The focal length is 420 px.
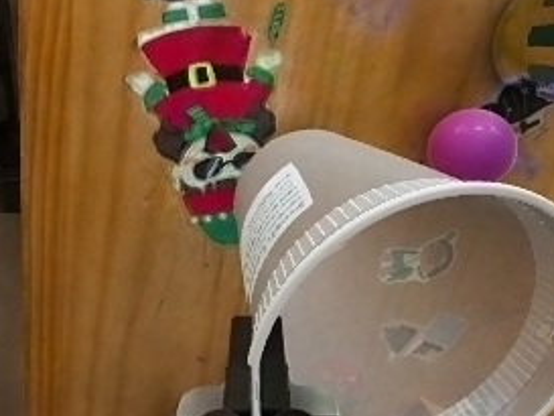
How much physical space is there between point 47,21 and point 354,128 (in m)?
0.184

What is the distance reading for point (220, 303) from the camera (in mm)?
296

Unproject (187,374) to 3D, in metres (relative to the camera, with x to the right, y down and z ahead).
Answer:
(-0.068, 0.124, 0.315)

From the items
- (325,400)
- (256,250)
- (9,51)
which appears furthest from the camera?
(9,51)

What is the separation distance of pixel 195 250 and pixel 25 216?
105mm

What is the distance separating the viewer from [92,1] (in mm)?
206

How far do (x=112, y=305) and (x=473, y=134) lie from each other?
0.818 feet

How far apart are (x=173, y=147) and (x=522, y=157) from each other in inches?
9.52

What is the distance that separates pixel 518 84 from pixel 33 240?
31.1 centimetres

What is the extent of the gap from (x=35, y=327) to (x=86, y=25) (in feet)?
0.643

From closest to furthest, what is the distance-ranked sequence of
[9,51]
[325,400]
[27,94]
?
[325,400], [27,94], [9,51]

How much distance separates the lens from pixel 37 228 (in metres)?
0.247

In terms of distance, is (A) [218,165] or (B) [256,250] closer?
(B) [256,250]

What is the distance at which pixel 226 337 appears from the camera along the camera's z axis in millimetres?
309

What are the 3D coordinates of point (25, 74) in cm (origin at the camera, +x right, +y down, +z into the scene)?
(-13.5, -7.2, 21.3)

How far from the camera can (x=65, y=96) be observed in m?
0.221

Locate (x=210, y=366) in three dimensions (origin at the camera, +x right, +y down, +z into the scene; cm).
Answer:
(-5.2, 11.8, 31.6)

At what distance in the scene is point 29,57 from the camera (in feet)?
0.689

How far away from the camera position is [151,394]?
1.033 feet

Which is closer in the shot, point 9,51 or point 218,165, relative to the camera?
point 218,165

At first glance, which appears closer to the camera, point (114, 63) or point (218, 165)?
point (114, 63)

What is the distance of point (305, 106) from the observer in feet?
0.829

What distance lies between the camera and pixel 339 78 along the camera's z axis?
250 mm
